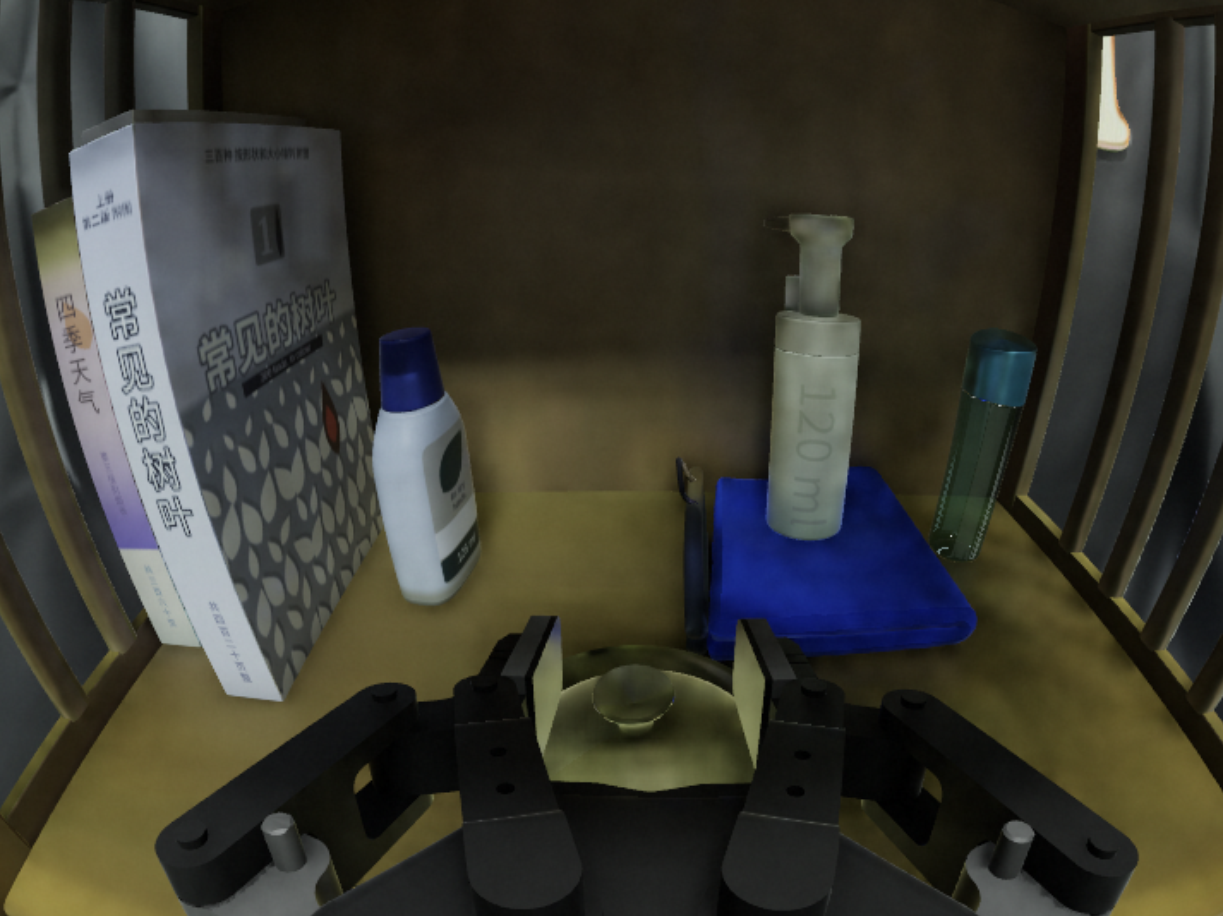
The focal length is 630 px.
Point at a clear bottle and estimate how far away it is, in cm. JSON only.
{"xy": [975, 482], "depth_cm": 32.7}
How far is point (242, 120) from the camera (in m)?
0.222
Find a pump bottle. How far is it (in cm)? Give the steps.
Position in the image: (798, 510)
Edge pixels: (770, 442), (850, 448)
Span in pixels = √((850 - 770)² + (448 - 442)²) = 80 px
Actual span ≈ 4.5 cm
Depth = focal length × actual span / span in pixels = 630 × 4.5 / 80 = 35.4 cm
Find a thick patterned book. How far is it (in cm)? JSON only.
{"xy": [222, 282], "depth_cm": 19.3}
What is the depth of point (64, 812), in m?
0.178
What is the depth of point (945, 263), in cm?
34.3
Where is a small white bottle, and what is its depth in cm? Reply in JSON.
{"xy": [441, 551], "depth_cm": 30.5}
